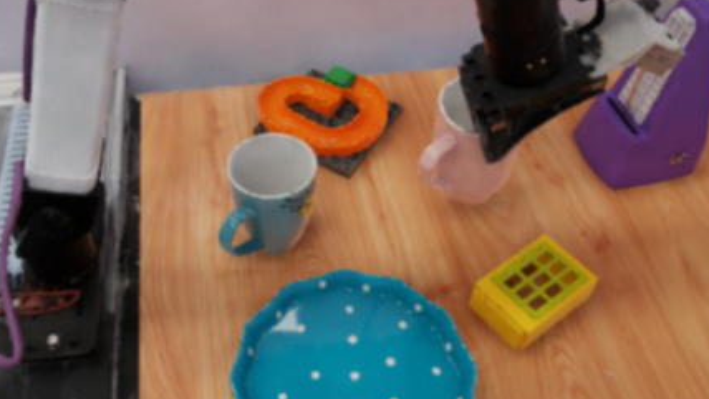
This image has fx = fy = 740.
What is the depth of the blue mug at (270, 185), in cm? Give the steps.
Actual size ≈ 11.5 cm
Edge pixels: (263, 251), (276, 134)
Size in the image = √((276 - 263)² + (251 - 134)²) = 118 px
Depth = focal length · actual size / size in the image = 740 · 11.5 / 118 = 72.1 cm
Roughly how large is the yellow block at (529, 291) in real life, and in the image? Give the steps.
Actual size ≈ 10.4 cm
Edge pixels: (488, 324), (572, 258)
Size in the image = √((572 - 488)² + (324 - 258)²) = 107 px
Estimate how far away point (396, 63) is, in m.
1.002
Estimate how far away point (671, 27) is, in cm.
71.8
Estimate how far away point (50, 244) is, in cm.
61.9
